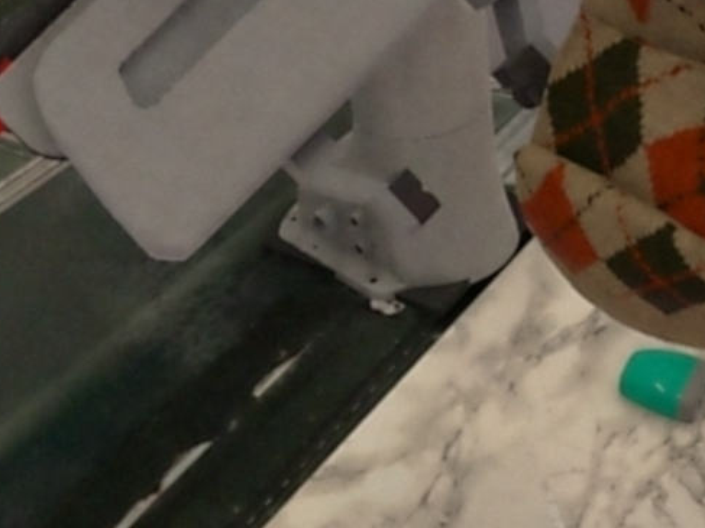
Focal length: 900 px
[INFO] grip width for the small teal block seen at 656,373 (cm): 4
